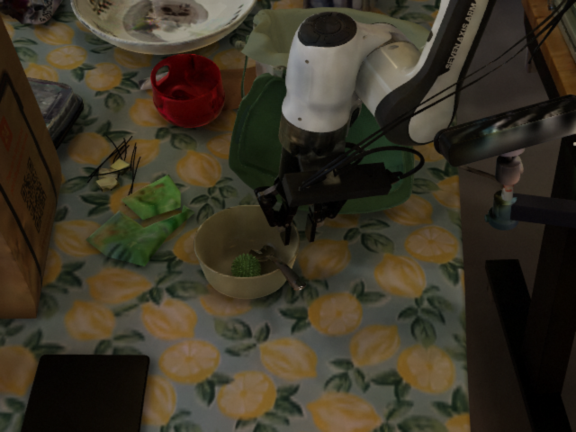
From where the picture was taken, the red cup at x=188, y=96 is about 1.98 m away.
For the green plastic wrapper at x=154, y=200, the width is 0.08 m.
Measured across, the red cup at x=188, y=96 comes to 0.11 m.
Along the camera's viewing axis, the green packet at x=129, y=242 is 1.73 m out.
